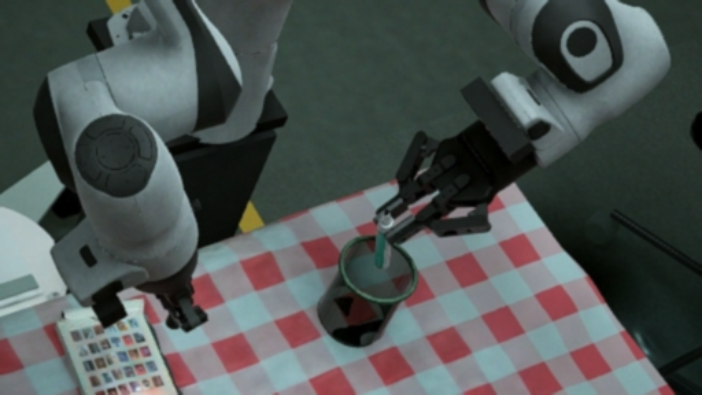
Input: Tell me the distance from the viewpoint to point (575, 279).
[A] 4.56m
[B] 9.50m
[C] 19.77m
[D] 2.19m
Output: [D] 2.19m
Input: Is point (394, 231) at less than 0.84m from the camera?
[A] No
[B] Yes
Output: [A] No
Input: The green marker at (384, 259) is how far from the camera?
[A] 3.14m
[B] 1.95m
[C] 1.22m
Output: [B] 1.95m
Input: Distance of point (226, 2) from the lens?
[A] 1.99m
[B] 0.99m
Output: [A] 1.99m
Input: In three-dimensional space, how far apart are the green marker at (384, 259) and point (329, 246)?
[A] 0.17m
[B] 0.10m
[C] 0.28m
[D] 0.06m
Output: [A] 0.17m
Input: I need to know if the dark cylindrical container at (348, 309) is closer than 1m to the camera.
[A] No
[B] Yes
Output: [A] No
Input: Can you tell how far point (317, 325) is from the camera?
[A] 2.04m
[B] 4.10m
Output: [A] 2.04m
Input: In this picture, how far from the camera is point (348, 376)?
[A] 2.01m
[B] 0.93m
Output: [A] 2.01m
